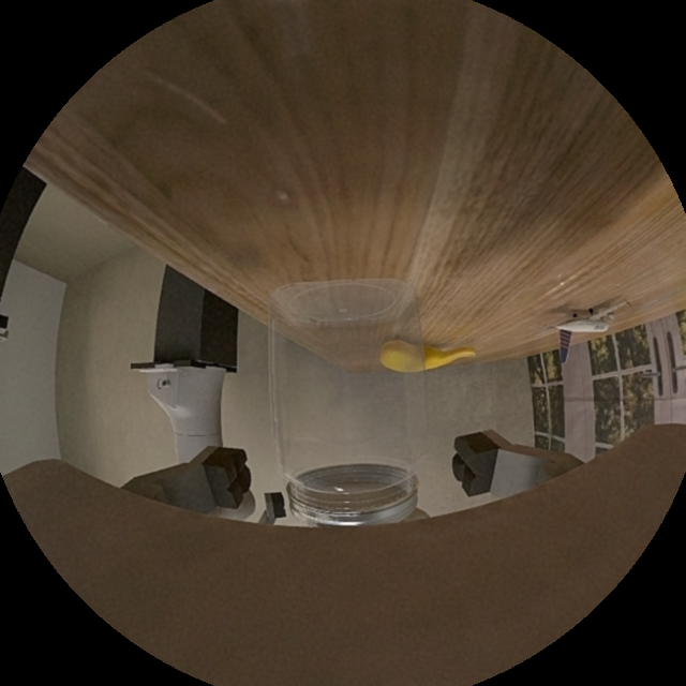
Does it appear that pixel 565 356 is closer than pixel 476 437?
No

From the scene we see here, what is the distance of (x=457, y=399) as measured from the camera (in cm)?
89.5

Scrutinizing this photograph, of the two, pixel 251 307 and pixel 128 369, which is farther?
pixel 128 369

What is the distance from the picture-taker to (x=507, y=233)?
0.080m

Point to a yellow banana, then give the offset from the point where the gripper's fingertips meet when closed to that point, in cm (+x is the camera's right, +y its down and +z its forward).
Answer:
[437,357], offset (13.5, -2.3, 26.5)

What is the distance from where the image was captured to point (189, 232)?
72 millimetres

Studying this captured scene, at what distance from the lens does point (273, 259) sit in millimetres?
101

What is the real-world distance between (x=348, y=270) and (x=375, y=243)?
0.083ft

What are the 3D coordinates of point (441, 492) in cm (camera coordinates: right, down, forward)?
(39.5, 60.3, 84.2)

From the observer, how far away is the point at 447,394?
0.902 meters

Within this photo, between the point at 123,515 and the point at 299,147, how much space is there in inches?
3.42

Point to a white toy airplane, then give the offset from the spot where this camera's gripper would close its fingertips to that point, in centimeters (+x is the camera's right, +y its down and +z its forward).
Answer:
(597, 323), offset (28.7, -6.6, 9.7)

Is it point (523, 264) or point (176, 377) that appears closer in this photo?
point (523, 264)

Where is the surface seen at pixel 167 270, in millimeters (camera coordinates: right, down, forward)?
(-405, -167, 469)

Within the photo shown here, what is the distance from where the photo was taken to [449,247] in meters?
0.095

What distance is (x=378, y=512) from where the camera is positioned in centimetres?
10.5

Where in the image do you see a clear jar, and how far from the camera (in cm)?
[357,429], 11.0 cm

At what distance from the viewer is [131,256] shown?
1180 mm

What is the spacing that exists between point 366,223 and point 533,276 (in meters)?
0.112

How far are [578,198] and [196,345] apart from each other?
0.519 meters
